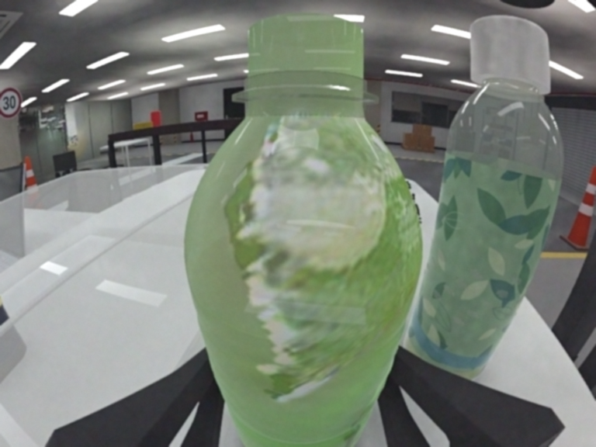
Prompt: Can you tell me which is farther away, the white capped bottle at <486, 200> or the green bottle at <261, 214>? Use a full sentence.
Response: Given the white capped bottle at <486, 200> and the green bottle at <261, 214>, the farther one from the lens is the white capped bottle.

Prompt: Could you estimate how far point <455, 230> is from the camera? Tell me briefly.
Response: The camera's distance to point <455, 230> comes out to 9.7 centimetres.

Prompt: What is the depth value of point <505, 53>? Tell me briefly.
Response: The camera is separated from point <505, 53> by 6.5 centimetres.

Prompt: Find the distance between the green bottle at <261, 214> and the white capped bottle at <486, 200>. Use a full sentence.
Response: From the green bottle at <261, 214> to the white capped bottle at <486, 200> it is 8.6 centimetres.

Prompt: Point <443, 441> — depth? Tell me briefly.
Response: The camera sees point <443, 441> at a depth of 8.7 centimetres.

